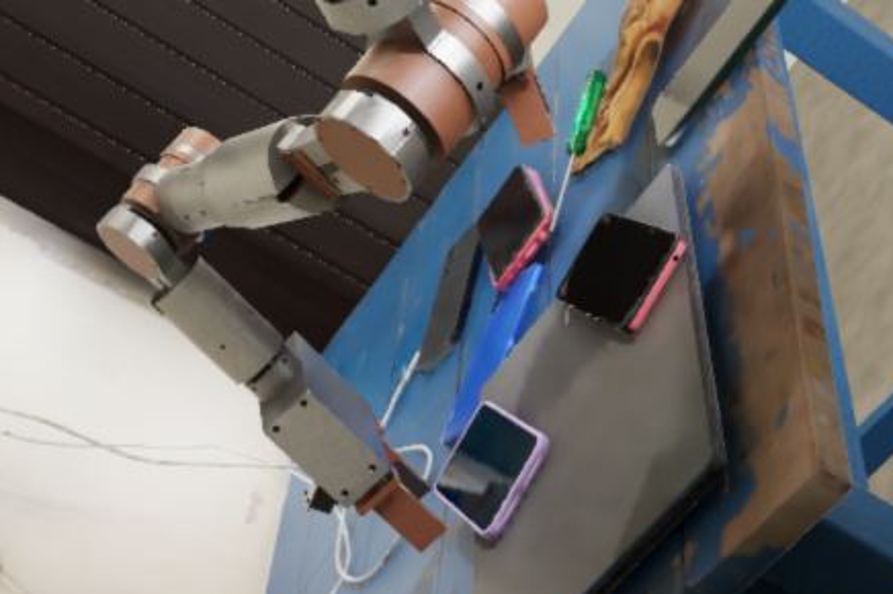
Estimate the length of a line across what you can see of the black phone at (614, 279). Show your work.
Physical span ≈ 7.6 cm
Edge pixels: (592, 317), (648, 223)
Apparent span = √((648 − 592)² + (317 − 223)²) = 109 px
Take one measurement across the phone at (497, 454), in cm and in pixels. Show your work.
Physical span ≈ 8.2 cm
Edge pixels: (462, 518), (518, 419)
Apparent span = √((518 − 462)² + (518 − 419)²) = 114 px
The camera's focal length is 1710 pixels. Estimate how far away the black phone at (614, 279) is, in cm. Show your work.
Distance = focal length × physical span ÷ apparent span = 1710 × 7.6 ÷ 109 = 119.2 cm
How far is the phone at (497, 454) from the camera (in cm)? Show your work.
Distance = focal length × physical span ÷ apparent span = 1710 × 8.2 ÷ 114 = 123.0 cm
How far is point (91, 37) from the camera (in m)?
2.046
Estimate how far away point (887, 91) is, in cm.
169.3
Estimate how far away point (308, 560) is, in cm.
165.5
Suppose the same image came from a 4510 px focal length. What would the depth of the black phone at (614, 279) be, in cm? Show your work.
Distance = focal length × physical span ÷ apparent span = 4510 × 7.6 ÷ 109 = 314.5 cm
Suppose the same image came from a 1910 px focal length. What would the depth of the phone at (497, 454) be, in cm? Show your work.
Distance = focal length × physical span ÷ apparent span = 1910 × 8.2 ÷ 114 = 137.4 cm
